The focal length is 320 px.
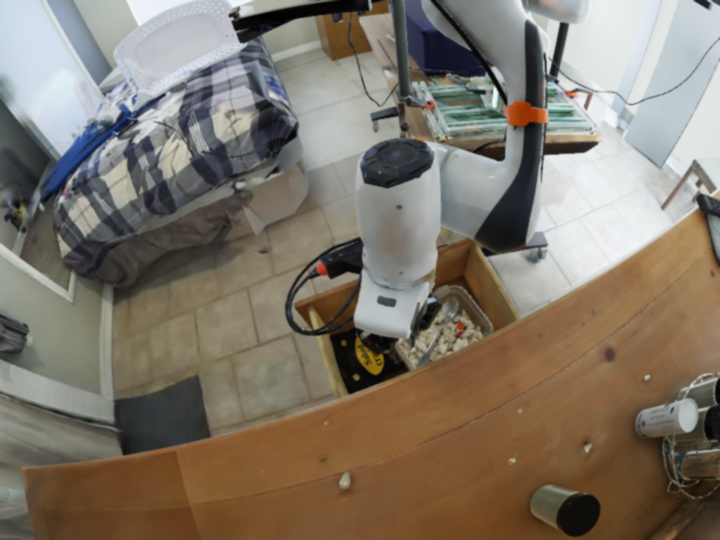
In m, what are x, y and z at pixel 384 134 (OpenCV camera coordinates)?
(0.155, -0.843, 1.881)

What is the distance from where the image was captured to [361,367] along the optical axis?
23.48 inches

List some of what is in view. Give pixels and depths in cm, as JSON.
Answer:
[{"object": "clear lunch box", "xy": [487, 329], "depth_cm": 55.8}, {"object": "spice jar", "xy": [543, 502], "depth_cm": 23.8}, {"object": "white spice shaker", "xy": [669, 425], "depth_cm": 21.2}, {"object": "metal spice rack", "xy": [670, 455], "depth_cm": 23.1}]

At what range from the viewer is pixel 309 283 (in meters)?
1.445

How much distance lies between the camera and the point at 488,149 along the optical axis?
0.768 meters

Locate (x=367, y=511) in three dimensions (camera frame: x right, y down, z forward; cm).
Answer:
(0.8, 27.3, 29.3)

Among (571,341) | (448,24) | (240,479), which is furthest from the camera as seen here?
(571,341)

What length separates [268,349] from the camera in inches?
51.88

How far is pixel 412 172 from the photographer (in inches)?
10.34

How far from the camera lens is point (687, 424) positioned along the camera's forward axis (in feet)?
0.636

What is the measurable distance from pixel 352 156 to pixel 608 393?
1.760 metres

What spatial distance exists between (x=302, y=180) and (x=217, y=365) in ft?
3.303

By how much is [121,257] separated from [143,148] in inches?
26.03

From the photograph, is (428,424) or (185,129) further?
(185,129)

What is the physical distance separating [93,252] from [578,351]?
1.921 metres

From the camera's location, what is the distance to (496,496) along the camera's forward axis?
11.02 inches

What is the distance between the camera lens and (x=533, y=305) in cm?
125.0

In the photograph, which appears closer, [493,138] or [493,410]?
[493,410]
